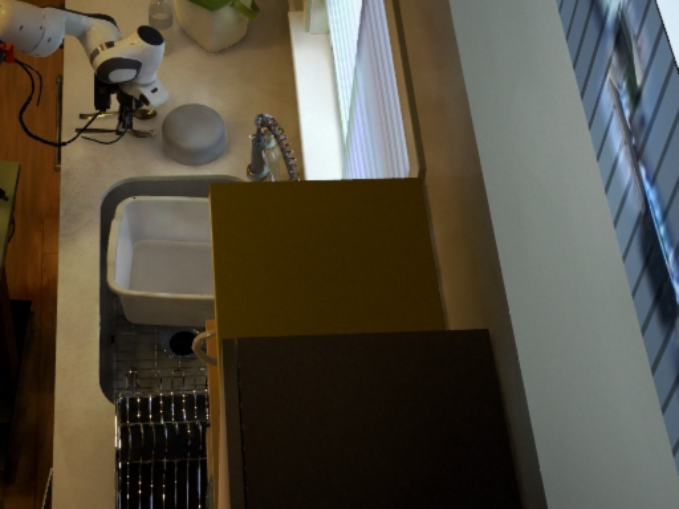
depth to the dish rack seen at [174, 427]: 3.3 m.
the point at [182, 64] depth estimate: 4.0 m.
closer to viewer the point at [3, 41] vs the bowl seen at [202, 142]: The point at [3, 41].
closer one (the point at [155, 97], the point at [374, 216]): The point at [374, 216].
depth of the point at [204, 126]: 3.8 m.
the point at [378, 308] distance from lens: 2.1 m.
